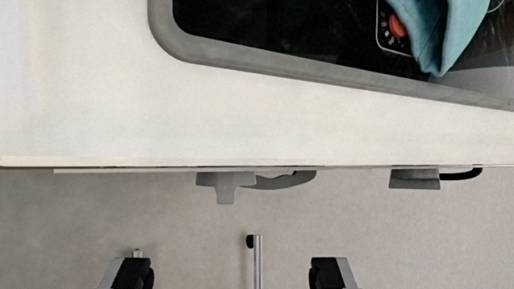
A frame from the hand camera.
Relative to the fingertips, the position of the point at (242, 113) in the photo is higher.
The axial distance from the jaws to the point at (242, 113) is 1.0 inches.
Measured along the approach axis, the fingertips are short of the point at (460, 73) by 3.8 inches.
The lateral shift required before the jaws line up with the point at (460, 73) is 5.5 inches to the right.
